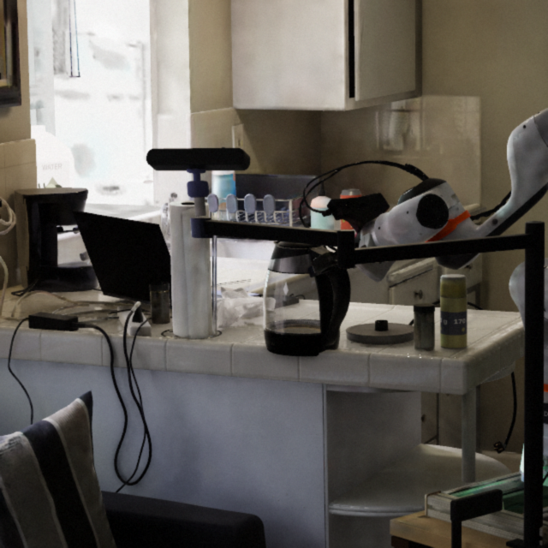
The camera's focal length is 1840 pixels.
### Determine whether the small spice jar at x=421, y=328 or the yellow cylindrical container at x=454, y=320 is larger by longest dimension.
The yellow cylindrical container

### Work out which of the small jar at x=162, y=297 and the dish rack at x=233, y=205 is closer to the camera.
The small jar

